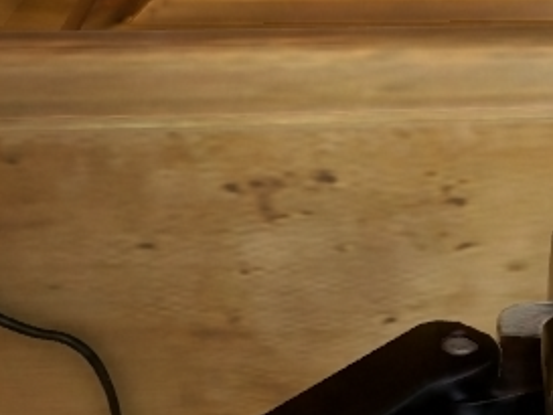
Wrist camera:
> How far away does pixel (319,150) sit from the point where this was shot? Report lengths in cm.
Around 21.2 cm.
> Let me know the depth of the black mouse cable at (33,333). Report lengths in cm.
Around 24.9 cm.
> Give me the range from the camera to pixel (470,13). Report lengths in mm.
Roughly 238 mm.
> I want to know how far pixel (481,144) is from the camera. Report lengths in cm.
Close to 20.7 cm.
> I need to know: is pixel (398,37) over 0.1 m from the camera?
yes
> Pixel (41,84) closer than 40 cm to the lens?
yes
